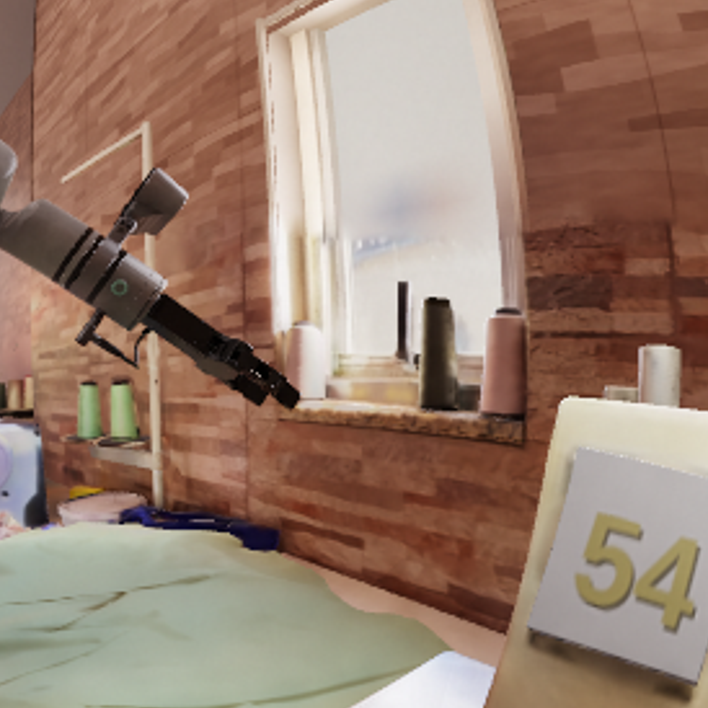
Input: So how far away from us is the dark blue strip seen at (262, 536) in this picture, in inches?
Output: 29.4in.
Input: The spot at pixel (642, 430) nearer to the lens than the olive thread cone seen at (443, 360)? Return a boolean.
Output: true
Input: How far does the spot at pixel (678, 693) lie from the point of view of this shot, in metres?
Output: That's 0.073m.
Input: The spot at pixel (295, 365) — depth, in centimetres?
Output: 76.7cm from the camera.
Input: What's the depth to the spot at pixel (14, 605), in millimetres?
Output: I'd say 446mm.
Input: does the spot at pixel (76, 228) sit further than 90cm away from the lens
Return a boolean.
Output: false
